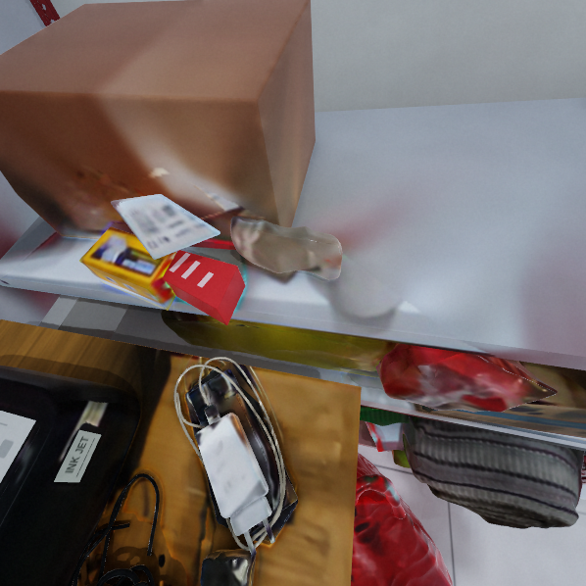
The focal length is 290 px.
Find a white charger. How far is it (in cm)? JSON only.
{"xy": [239, 470], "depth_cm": 27.4}
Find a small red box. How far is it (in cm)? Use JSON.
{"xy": [196, 276], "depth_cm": 29.2}
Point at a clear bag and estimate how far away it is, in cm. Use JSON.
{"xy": [264, 247], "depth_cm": 28.5}
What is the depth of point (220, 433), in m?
0.295
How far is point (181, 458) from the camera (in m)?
0.321
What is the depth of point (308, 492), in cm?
28.5
